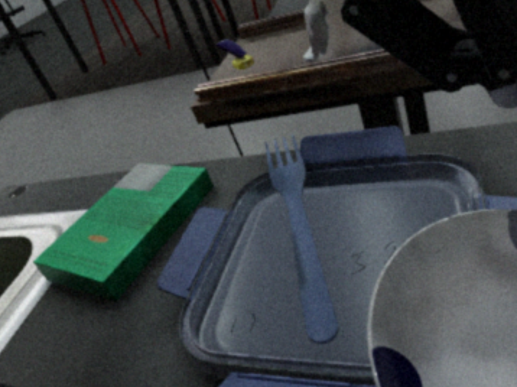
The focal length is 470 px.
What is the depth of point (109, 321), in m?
0.319
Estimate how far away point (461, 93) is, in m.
2.029
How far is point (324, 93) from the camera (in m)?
0.708
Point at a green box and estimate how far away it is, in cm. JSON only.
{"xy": [159, 211], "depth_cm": 37.1}
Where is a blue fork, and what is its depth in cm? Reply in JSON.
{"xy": [322, 309], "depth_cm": 26.1}
